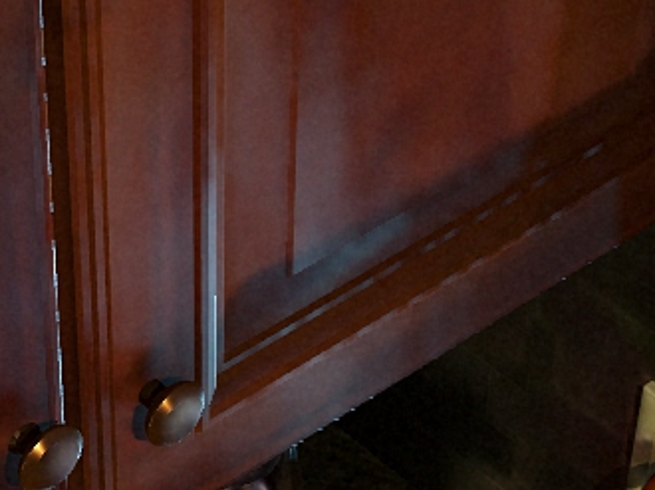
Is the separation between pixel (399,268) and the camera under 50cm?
no
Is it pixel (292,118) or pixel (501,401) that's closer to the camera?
pixel (292,118)
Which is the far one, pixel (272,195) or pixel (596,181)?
pixel (596,181)
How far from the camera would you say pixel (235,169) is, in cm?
approx. 99.7cm
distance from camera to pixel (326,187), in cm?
approx. 103.3cm
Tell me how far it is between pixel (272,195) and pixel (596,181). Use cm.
approx. 22.3cm
